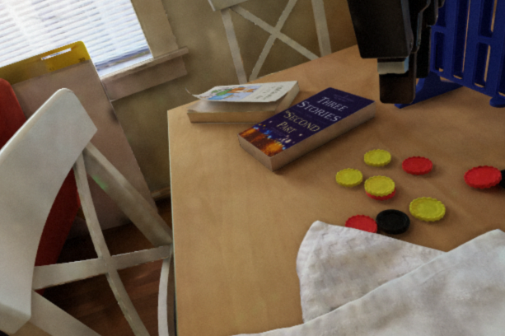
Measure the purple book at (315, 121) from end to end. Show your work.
True size ≈ 19.8 cm
Edges: (251, 155), (363, 97)
Size in the image = √((363 − 251)² + (155 − 97)²) = 126 px
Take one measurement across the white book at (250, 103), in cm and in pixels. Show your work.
True size ≈ 21.0 cm
Edges: (187, 108), (292, 100)
Size in the image = √((292 − 187)² + (108 − 100)²) = 105 px
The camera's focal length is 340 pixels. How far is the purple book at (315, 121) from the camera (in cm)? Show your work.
Depth = focal length × true size / size in the image = 340 × 19.8 / 126 = 53.4 cm
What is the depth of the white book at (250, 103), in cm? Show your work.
Depth = focal length × true size / size in the image = 340 × 21.0 / 105 = 68.0 cm
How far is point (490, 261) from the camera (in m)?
0.29
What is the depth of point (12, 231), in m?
0.38
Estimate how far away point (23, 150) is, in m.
0.48
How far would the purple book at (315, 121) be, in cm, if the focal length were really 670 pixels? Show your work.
Depth = focal length × true size / size in the image = 670 × 19.8 / 126 = 105.3 cm
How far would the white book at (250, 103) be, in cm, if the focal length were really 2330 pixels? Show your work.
Depth = focal length × true size / size in the image = 2330 × 21.0 / 105 = 466.0 cm
